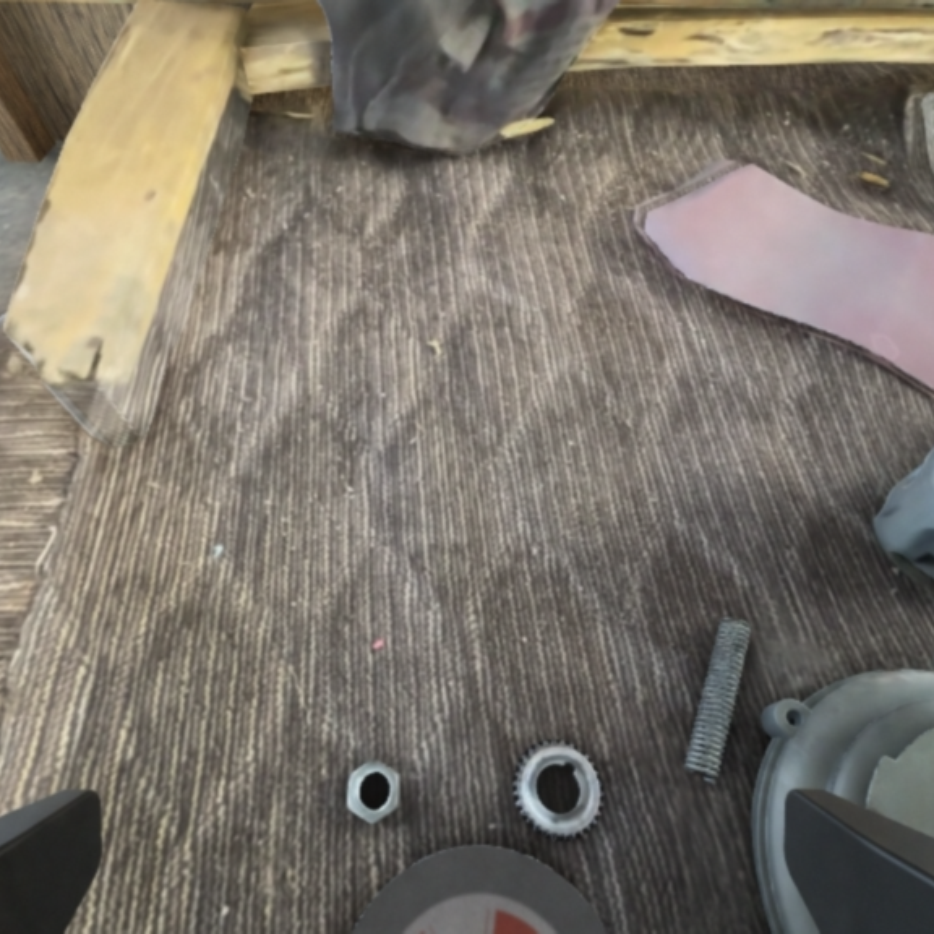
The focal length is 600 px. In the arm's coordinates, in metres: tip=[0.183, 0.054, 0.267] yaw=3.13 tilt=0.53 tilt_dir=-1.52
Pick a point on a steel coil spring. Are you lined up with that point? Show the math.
Steel coil spring: at (720, 709)
Going straight down, the gripper lands at: (464, 799)
Offset right in the image ≈ 0.102 m
Offset up in the image ≈ 0.032 m
Image right, in the arm's axes = (cos(yaw), sin(yaw)) = (cos(3.13), sin(3.13)) = (-1.000, 0.012)
Image up, in the arm's axes = (-sin(yaw), cos(yaw)) = (-0.012, -1.000)
Move = offset right × image right + offset up × image up = 0.102 × (-1.000, 0.012) + 0.032 × (-0.012, -1.000) = (-0.102, -0.031) m
Goal = tip + move = (0.183, 0.054) + (-0.102, -0.031) = (0.081, 0.023) m
Length of the move = √((-0.102)² + (-0.031)²) = 0.107 m
Lined up (within 0.02 m)? 0.107 ≥ 0.02, so no
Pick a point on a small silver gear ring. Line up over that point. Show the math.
Small silver gear ring: at (558, 779)
Going straight down, the gripper lands at: (464, 799)
Offset right in the image ≈ 0.037 m
Offset up in the image ≈ 0.007 m
Image right, in the arm's axes = (cos(yaw), sin(yaw)) = (cos(3.13), sin(3.13)) = (-1.000, 0.012)
Image up, in the arm's axes = (-sin(yaw), cos(yaw)) = (-0.012, -1.000)
Move = offset right × image right + offset up × image up = 0.037 × (-1.000, 0.012) + 0.007 × (-0.012, -1.000) = (-0.037, -0.007) m
Goal = tip + move = (0.183, 0.054) + (-0.037, -0.007) = (0.146, 0.047) m
Length of the move = √((-0.037)² + (-0.007)²) = 0.038 m
Already lined up (within 0.02 m)? 0.038 ≥ 0.02, so no
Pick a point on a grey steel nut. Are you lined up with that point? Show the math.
Grey steel nut: at (373, 785)
Going straight down, the gripper lands at: (464, 799)
Offset right in the image ≈ -0.035 m
Offset up in the image ≈ 0.006 m
Image right, in the arm's axes = (cos(yaw), sin(yaw)) = (cos(3.13), sin(3.13)) = (-1.000, 0.012)
Image up, in the arm's axes = (-sin(yaw), cos(yaw)) = (-0.012, -1.000)
Move = offset right × image right + offset up × image up = -0.035 × (-1.000, 0.012) + 0.006 × (-0.012, -1.000) = (0.035, -0.006) m
Goal = tip + move = (0.183, 0.054) + (0.035, -0.006) = (0.218, 0.048) m
Length of the move = √(0.035² + (-0.006)²) = 0.036 m
Lined up (within 0.02 m)? 0.036 ≥ 0.02, so no
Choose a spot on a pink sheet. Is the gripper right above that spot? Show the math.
Pink sheet: at (844, 257)
Going straight down, the gripper lands at: (464, 799)
Offset right in the image ≈ 0.223 m
Offset up in the image ≈ 0.276 m
Image right, in the arm's axes = (cos(yaw), sin(yaw)) = (cos(3.13), sin(3.13)) = (-1.000, 0.012)
Image up, in the arm's axes = (-sin(yaw), cos(yaw)) = (-0.012, -1.000)
Move = offset right × image right + offset up × image up = 0.223 × (-1.000, 0.012) + 0.276 × (-0.012, -1.000) = (-0.226, -0.273) m
Goal = tip + move = (0.183, 0.054) + (-0.226, -0.273) = (-0.043, -0.219) m
Length of the move = √((-0.226)² + (-0.273)²) = 0.354 m
Lined up (within 0.02 m)? 0.354 ≥ 0.02, so no
